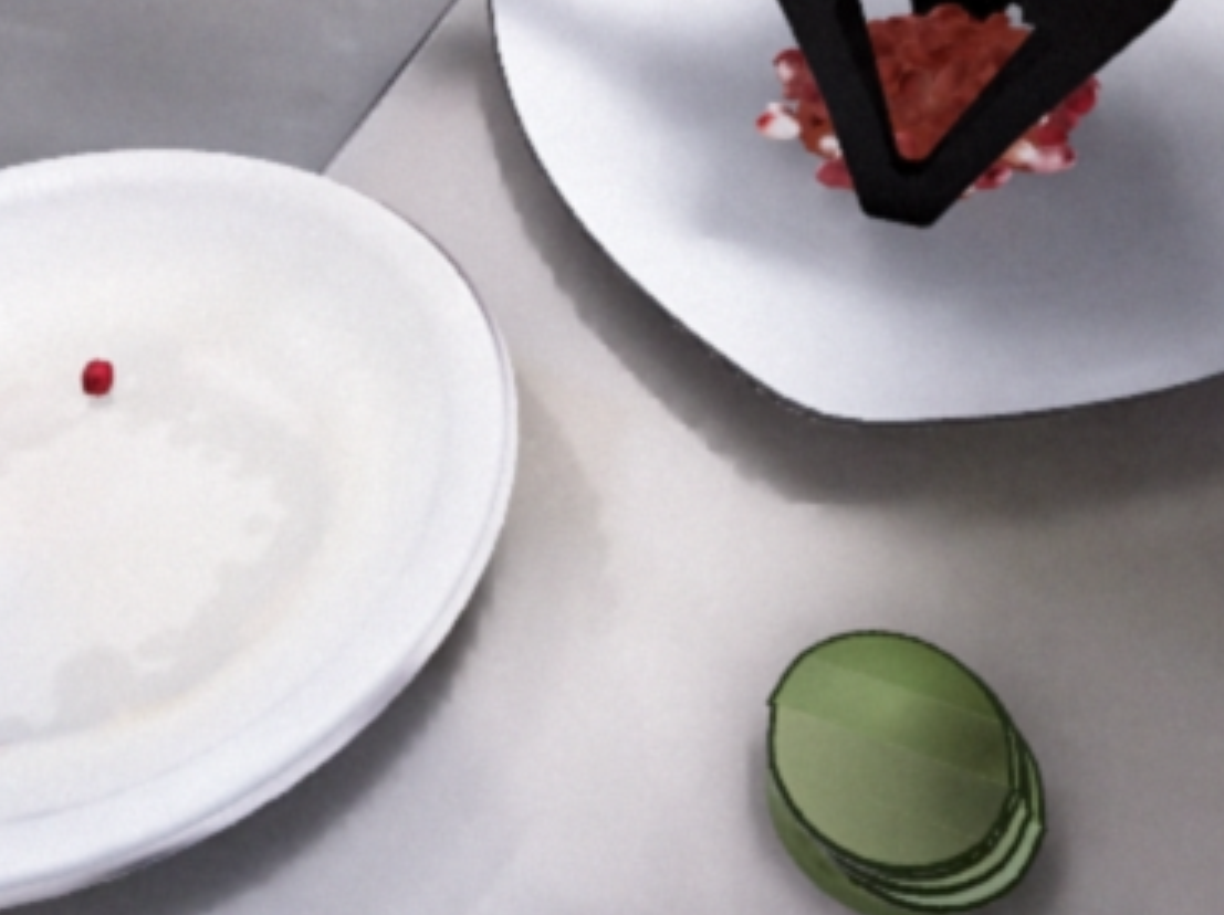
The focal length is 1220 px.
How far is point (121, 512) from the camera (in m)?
0.21
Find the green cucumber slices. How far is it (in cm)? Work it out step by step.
Location: (874, 737)
Endpoints: (766, 752), (1015, 752)
Size in the image = 1015 - 766 = 249 px
Real size: about 3.5 cm
Distance = focal length * real size / size in the image = 1220 * 3.5 / 249 = 17.1 cm
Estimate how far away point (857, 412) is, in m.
0.20
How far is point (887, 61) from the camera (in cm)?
26.2
